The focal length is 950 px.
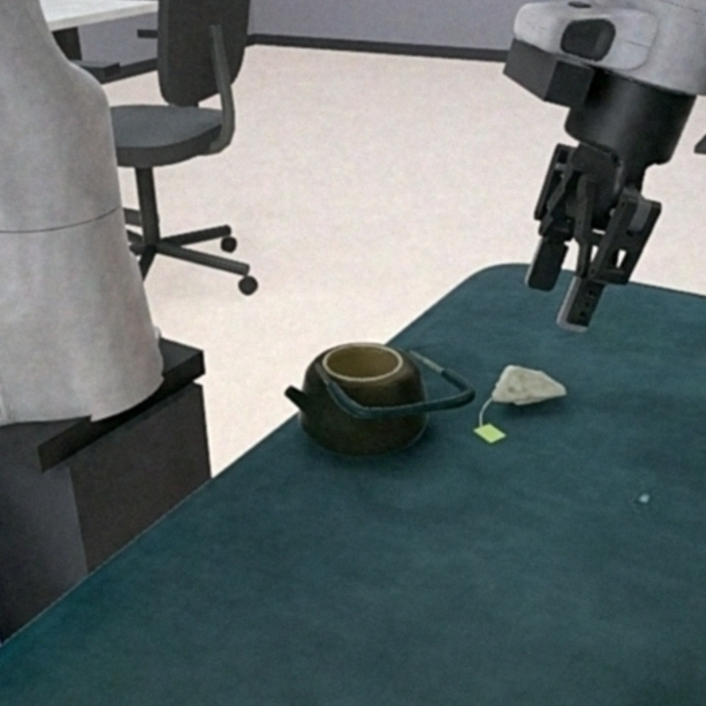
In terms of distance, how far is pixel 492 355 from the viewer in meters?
0.790

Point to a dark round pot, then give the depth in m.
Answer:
(370, 402), 0.632 m

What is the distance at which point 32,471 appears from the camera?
682 millimetres

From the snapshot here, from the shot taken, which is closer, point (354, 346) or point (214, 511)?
point (214, 511)

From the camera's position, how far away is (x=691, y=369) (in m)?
0.763

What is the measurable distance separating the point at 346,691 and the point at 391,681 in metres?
0.024

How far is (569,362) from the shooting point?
2.549 feet

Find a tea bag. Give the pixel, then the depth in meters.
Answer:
(515, 378), 0.705 meters

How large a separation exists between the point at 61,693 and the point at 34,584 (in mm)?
301

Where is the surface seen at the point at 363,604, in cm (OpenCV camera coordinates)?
(0.6, 13.9, 52.2)

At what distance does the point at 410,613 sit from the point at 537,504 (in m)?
0.130

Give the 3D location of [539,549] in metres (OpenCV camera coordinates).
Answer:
(0.111, 0.116, 0.563)

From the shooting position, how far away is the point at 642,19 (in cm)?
57.0

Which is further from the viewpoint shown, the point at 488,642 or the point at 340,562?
the point at 340,562

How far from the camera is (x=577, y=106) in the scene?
0.581 meters

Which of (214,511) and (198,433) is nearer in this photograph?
(214,511)

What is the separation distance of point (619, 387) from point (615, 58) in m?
0.264

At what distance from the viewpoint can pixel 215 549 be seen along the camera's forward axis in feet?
1.860

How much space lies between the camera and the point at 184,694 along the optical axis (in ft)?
1.529
